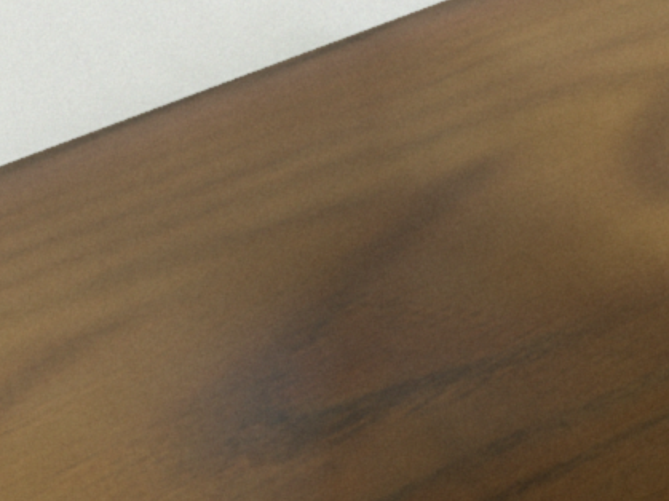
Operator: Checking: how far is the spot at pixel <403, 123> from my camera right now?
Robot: approximately 22.2 cm
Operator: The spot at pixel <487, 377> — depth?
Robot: approximately 17.4 cm
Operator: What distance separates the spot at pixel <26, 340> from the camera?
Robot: approximately 20.3 cm
